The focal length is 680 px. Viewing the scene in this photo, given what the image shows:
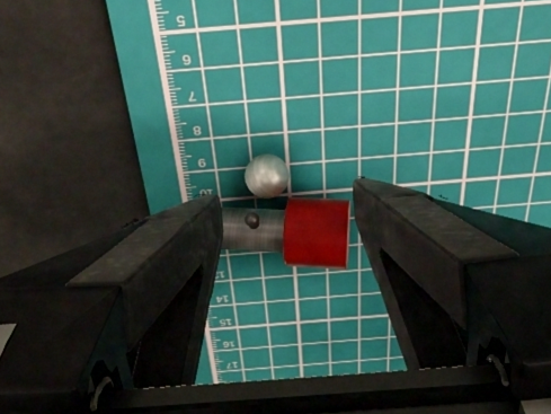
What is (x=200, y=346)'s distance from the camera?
0.145m

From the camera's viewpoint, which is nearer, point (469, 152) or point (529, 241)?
point (529, 241)

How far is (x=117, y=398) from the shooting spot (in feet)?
0.296

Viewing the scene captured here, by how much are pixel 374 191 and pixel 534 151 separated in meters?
0.066

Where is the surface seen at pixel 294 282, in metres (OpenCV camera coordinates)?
(0.006, 0.024, 0.212)

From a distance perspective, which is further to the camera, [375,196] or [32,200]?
[32,200]

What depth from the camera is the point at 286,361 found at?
232 mm

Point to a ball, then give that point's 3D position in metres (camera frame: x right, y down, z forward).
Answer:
(267, 174), at (-0.002, -0.009, 0.177)

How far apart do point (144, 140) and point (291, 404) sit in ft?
0.357

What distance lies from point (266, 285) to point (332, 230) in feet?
0.139

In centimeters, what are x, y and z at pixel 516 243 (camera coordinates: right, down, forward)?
(3.6, 0.5, 10.2)

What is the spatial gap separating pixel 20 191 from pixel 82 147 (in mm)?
24

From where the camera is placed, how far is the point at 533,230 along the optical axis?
0.108 meters

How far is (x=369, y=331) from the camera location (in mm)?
225

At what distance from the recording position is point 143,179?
0.189 meters

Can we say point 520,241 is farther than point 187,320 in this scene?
No

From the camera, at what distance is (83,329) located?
88 millimetres

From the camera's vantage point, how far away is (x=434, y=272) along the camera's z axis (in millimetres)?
109

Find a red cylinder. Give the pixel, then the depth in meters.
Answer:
(326, 241), 0.179 meters
